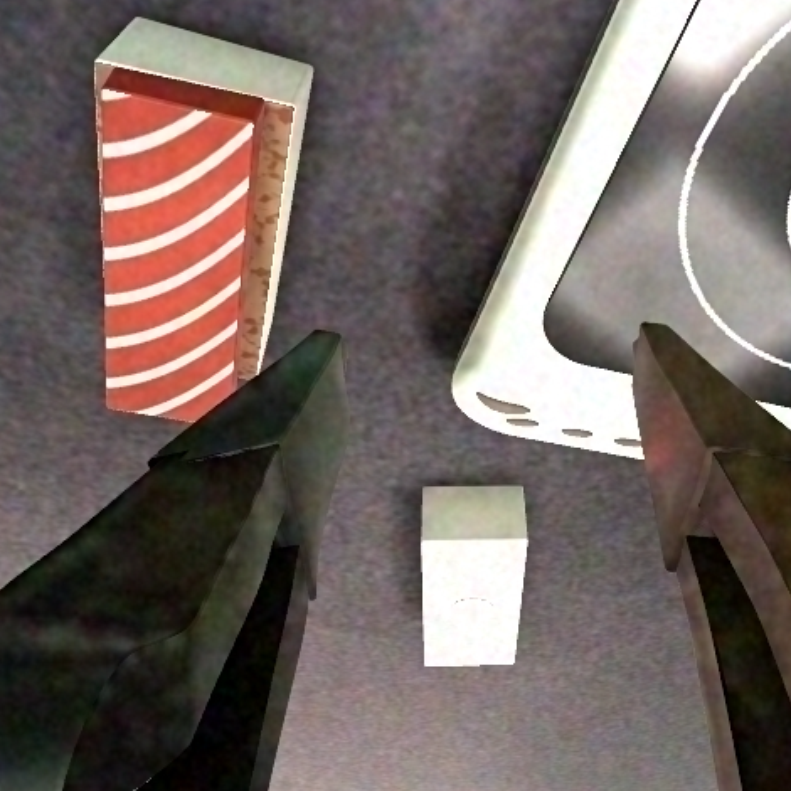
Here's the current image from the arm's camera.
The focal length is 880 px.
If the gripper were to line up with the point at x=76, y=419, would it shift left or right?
The point at x=76, y=419 lies to the gripper's left.
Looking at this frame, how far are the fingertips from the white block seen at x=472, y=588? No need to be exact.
The distance separating the white block seen at x=472, y=588 from the fingertips is 16 cm.
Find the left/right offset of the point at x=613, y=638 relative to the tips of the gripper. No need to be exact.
Compared with the fingertips, the point at x=613, y=638 sits off to the side by 5 cm to the right.
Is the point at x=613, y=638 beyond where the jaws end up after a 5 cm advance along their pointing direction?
yes
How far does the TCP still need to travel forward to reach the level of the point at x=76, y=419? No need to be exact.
The approach depth from the fingertips to the point at x=76, y=419 is about 7 cm.
